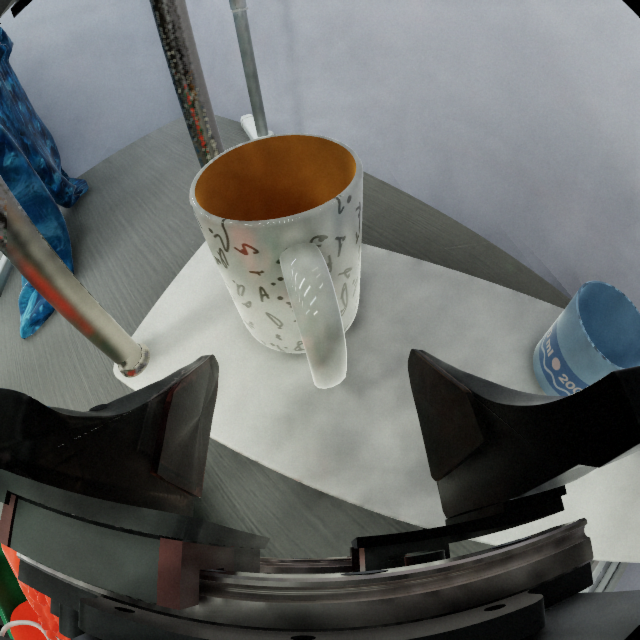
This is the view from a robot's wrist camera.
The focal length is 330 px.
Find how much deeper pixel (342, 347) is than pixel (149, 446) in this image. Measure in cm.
~5.2 centimetres
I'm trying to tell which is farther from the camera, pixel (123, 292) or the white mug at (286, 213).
pixel (123, 292)
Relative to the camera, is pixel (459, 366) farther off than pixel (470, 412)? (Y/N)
Y
